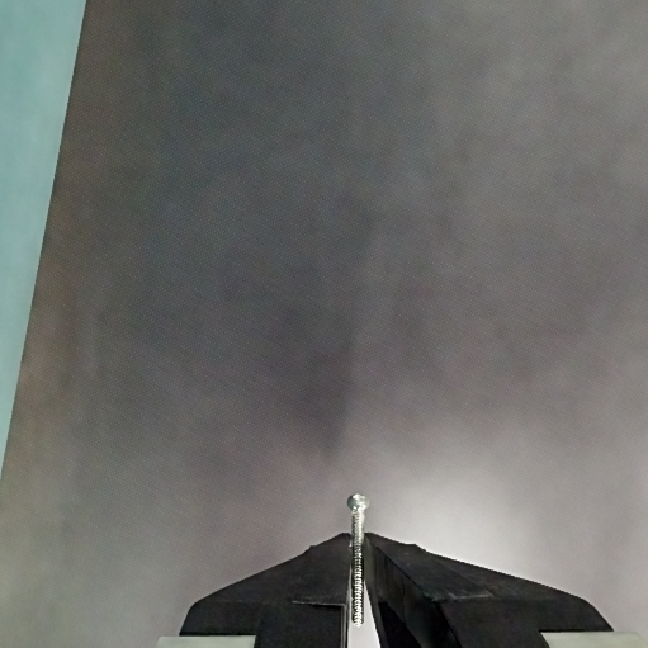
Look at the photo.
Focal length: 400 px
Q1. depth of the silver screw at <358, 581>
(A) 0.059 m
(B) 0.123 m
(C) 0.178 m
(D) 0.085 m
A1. (B)

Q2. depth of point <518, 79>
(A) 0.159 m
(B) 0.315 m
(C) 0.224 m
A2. (A)

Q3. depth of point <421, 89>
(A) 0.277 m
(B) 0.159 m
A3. (B)

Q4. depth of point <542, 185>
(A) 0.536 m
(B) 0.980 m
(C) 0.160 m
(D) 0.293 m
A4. (C)

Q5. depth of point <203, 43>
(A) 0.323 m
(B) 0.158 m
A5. (B)

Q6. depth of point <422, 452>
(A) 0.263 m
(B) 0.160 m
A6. (B)

